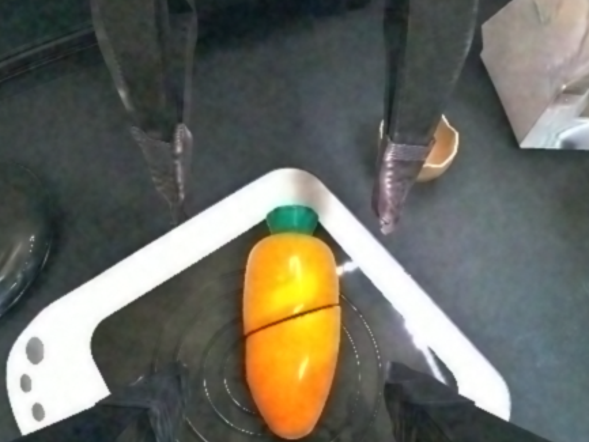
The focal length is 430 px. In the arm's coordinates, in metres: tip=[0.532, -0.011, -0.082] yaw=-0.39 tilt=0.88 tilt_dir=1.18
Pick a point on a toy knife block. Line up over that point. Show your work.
Toy knife block: at (574, 22)
Going straight down, the gripper lands at: (286, 377)
Error right in the image: about 0.147 m
Error up in the image: about 0.150 m
Image right, in the arm's axes = (cos(yaw), sin(yaw)) = (cos(-0.39), sin(-0.39)) = (0.925, -0.380)
Image up, in the arm's axes = (-sin(yaw), cos(yaw)) = (0.380, 0.925)
Move = error right * image right + error up * image up = 0.147 * (0.925, -0.380) + 0.150 * (0.380, 0.925) = (0.193, 0.083) m
New position = tip + move = (0.532, -0.011) + (0.193, 0.083) = (0.725, 0.072) m
Length of the move = sqrt(0.193^2 + 0.083^2) = 0.210 m
Lined up to begin with (within 0.02 m)? 0.210 >= 0.02, so no
